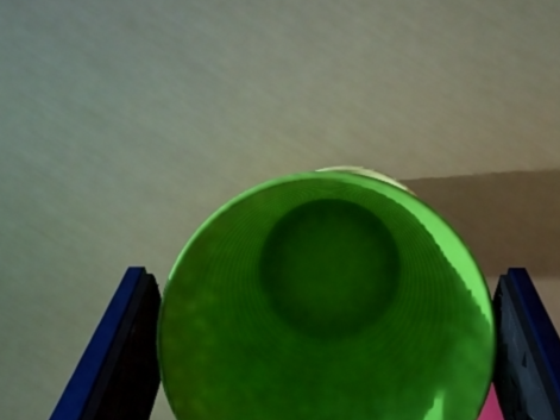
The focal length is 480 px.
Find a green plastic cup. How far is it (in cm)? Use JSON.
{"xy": [328, 357], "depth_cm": 17.1}
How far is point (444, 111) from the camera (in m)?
0.276
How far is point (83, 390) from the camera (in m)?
0.086
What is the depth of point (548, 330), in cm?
9.7
